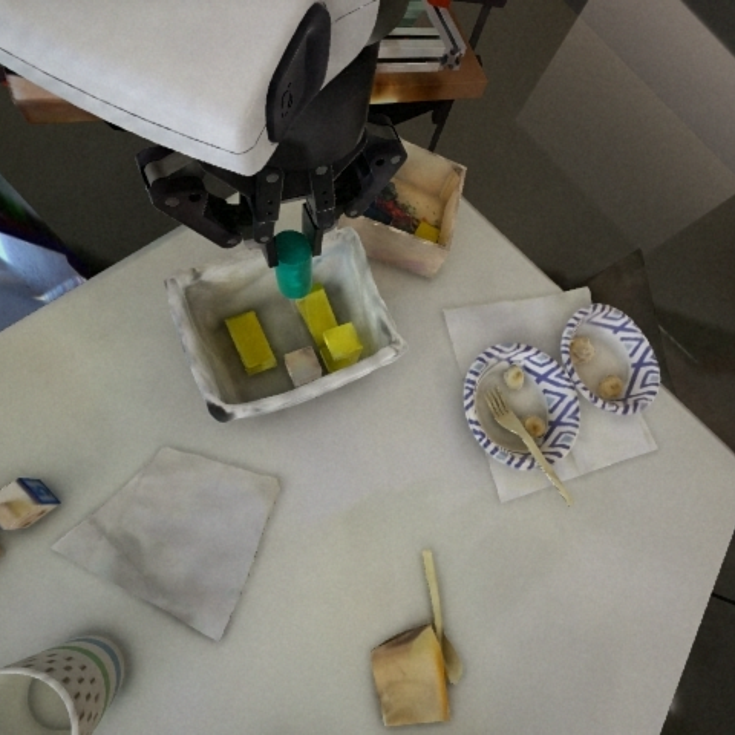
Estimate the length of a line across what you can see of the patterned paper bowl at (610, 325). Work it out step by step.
Physical size ≈ 15.0 cm
Edges: (569, 320), (652, 402)
Size in the image = √((652 - 569)² + (402 - 320)²) = 117 px
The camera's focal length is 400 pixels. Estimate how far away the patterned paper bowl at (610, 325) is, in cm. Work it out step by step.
Depth = focal length × physical size / size in the image = 400 × 15.0 / 117 = 51.3 cm
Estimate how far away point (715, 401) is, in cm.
161.7
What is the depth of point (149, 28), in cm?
7.9
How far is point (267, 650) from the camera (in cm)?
35.1
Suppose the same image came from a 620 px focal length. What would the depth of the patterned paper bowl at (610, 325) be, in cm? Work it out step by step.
Depth = focal length × physical size / size in the image = 620 × 15.0 / 117 = 79.5 cm
